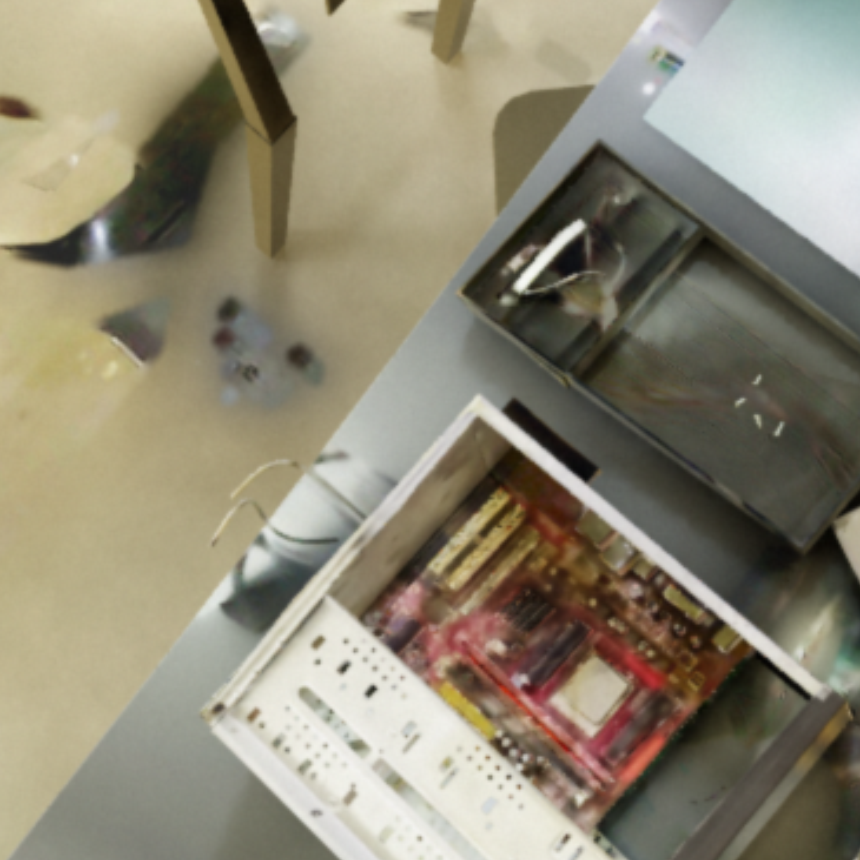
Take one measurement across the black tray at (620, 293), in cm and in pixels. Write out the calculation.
Actual span ≈ 17.2 cm
Opposite edges: (631, 429), (760, 261)
Apparent span = √((760 − 631)² + (429 − 261)²) = 212 px
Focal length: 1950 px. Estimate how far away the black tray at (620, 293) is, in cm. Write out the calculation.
Depth = focal length × actual span / apparent span = 1950 × 17.2 / 212 = 158.2 cm
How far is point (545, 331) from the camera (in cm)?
154.2
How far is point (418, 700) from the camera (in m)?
1.369
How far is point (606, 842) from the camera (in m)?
1.453
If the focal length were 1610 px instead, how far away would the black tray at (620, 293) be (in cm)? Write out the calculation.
Depth = focal length × actual span / apparent span = 1610 × 17.2 / 212 = 130.6 cm
